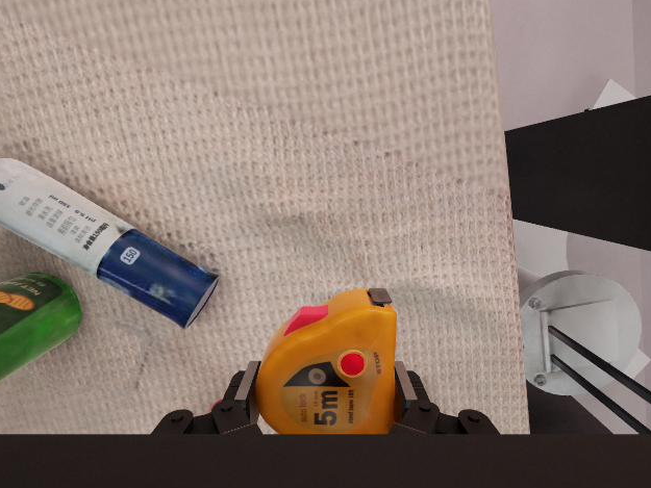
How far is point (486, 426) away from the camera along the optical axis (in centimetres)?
14.4

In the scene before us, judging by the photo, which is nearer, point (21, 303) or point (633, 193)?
point (21, 303)

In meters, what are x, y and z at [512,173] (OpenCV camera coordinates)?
(0.296, -0.111, 0.589)

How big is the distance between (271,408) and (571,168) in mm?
454

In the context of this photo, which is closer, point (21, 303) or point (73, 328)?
point (21, 303)

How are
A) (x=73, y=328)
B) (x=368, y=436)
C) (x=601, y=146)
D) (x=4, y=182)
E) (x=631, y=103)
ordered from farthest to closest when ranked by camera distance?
(x=601, y=146)
(x=631, y=103)
(x=73, y=328)
(x=4, y=182)
(x=368, y=436)

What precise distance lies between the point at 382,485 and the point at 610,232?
462 mm

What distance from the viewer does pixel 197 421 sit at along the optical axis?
0.154 m

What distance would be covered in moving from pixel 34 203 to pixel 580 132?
1.732 ft

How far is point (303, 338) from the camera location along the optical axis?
0.167 meters

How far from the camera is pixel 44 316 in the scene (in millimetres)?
276

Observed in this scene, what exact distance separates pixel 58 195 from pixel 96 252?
0.050 metres

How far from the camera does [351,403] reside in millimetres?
172

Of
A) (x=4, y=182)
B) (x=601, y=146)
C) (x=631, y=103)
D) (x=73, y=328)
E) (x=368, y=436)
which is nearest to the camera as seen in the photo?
(x=368, y=436)

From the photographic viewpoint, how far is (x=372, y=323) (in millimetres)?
165

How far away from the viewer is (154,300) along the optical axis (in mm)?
267

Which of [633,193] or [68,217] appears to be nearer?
[68,217]

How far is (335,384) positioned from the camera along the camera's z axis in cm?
17.0

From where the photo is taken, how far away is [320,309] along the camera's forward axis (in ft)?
0.592

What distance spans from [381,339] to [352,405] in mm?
35

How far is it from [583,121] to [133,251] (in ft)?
1.560

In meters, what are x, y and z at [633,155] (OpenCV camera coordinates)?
(0.294, -0.084, 0.355)

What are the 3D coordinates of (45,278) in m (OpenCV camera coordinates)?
(-0.225, 0.028, 0.302)
